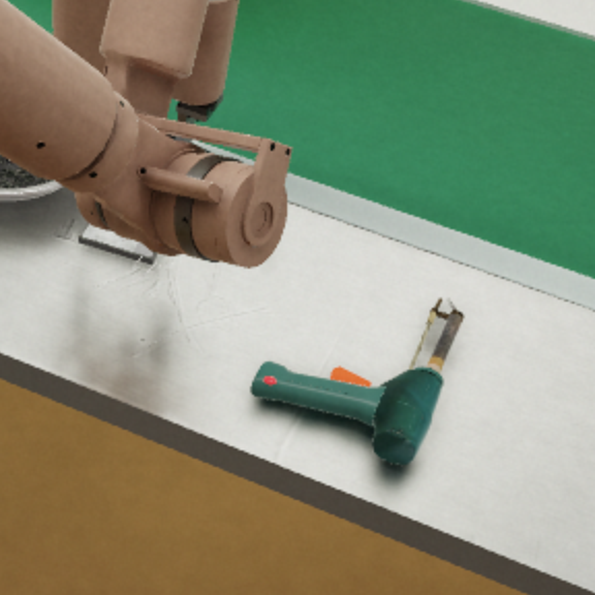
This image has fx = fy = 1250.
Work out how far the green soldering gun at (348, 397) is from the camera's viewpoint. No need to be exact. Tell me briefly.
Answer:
Close to 102 centimetres.
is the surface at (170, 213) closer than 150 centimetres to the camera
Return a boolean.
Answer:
True
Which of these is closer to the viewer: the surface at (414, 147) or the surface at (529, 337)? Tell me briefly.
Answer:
Going with the surface at (529, 337).
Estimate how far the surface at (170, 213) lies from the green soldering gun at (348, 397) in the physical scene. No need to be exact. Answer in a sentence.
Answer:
That's roughly 27 centimetres.
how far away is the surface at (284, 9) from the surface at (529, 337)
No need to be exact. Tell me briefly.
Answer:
roughly 53 centimetres
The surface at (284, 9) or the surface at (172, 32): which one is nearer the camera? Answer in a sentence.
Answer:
The closer one is the surface at (172, 32).
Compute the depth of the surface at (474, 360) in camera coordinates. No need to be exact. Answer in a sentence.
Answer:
The camera is 110 centimetres from the surface at (474, 360).
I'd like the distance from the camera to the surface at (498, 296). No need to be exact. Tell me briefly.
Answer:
Depth: 116 centimetres.
